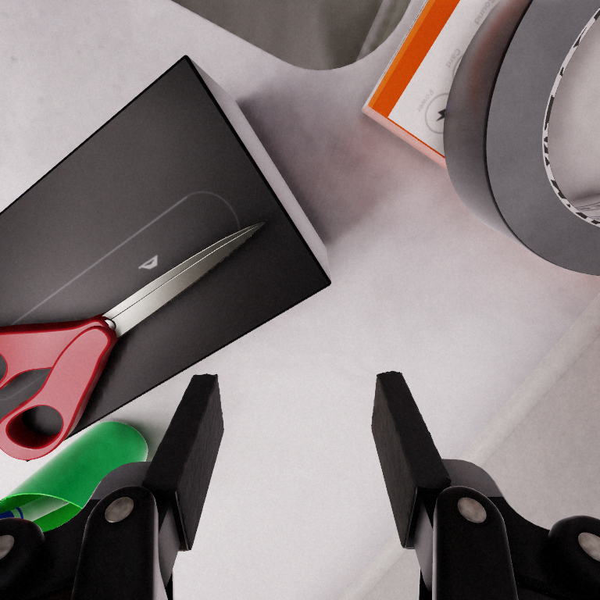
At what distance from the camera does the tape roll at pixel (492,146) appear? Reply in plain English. Around 4.4 inches.
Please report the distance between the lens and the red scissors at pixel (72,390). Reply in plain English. 6.2 inches, roughly.
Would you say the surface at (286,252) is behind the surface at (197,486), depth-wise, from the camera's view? Yes.
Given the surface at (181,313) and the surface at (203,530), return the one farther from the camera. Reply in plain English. I think the surface at (203,530).
